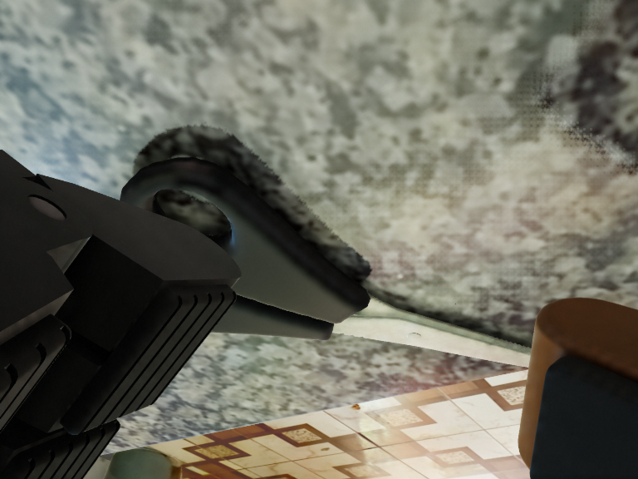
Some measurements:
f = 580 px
depth from camera for the surface at (x=390, y=392)
(Unit: inches)
=> about 10.6 inches
depth from camera for the surface at (x=545, y=64)
(Unit: inches)
=> about 5.2 inches
depth from camera for the surface at (x=581, y=371)
(Unit: inches)
=> about 2.8 inches
depth from camera for the surface at (x=81, y=86)
(Unit: inches)
=> about 5.8 inches
depth from camera for the black-handled scissors at pixel (x=284, y=274)
(Unit: inches)
=> about 7.2 inches
